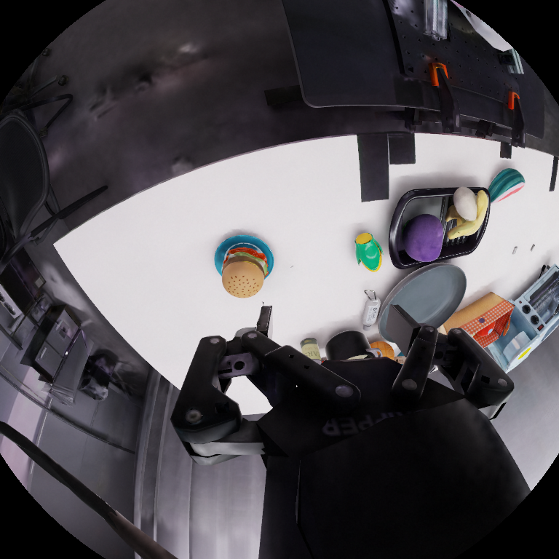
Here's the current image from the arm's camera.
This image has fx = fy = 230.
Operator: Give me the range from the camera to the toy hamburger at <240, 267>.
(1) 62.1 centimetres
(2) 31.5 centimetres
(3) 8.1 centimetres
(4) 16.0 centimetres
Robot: 2
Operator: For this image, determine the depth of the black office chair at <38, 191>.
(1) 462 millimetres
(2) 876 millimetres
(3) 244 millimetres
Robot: 1
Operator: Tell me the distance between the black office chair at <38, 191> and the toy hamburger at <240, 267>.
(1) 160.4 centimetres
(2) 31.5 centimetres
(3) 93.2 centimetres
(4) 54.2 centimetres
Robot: 3
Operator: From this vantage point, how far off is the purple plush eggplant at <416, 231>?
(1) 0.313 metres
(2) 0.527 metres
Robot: 1
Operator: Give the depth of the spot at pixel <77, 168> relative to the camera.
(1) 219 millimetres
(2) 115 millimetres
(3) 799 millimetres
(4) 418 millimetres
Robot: 3
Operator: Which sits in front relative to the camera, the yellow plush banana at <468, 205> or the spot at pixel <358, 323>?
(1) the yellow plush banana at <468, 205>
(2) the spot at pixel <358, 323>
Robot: 1
